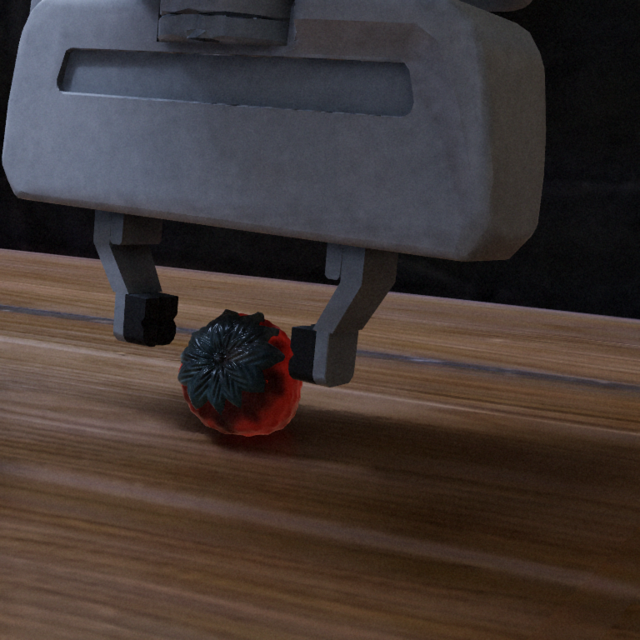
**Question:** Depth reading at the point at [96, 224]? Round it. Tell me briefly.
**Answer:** Approximately 0.41 metres.

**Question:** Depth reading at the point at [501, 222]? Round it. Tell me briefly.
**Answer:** Approximately 0.33 metres.

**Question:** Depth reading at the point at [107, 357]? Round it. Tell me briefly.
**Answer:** Approximately 0.54 metres.

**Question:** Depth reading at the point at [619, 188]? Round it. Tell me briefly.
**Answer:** Approximately 0.81 metres.

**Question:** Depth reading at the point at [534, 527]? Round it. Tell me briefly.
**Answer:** Approximately 0.33 metres.

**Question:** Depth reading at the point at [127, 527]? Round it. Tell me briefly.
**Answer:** Approximately 0.31 metres.

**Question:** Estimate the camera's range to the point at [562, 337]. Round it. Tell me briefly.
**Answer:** 0.68 metres, roughly.

